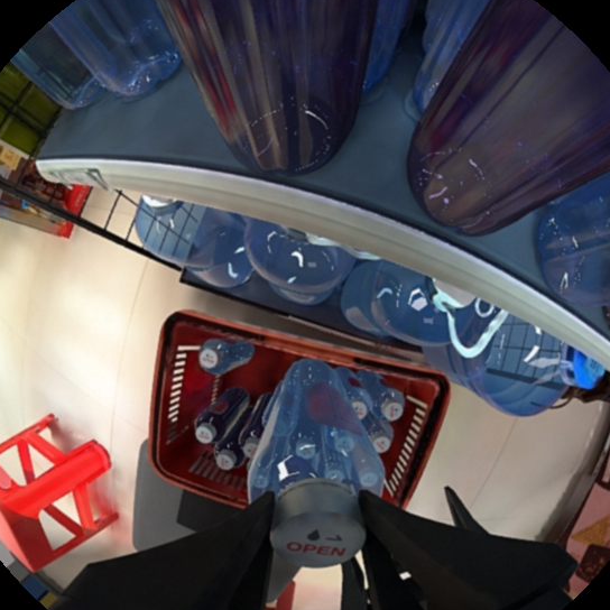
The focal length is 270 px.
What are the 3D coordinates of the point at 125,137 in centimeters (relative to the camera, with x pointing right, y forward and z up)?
(-11.7, 12.4, 11.1)

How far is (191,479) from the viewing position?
0.377 metres

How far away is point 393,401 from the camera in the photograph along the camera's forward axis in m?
0.387

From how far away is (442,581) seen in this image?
22 mm

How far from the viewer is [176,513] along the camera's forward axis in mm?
442

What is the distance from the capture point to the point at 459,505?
137 millimetres

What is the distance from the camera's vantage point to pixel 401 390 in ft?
1.635

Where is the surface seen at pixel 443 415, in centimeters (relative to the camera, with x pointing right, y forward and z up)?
(22.2, 36.6, -17.5)

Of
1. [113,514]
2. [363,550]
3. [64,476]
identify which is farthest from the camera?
[113,514]

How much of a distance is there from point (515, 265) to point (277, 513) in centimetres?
16.1

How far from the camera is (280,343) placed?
388 mm

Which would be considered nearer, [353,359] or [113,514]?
[353,359]

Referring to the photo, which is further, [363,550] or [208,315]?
[208,315]

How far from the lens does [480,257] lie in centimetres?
11.7

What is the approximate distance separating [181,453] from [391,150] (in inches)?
22.28

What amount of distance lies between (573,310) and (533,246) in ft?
0.181

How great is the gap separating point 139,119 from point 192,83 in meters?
0.042

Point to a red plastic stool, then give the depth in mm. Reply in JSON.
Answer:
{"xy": [99, 460], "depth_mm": 598}
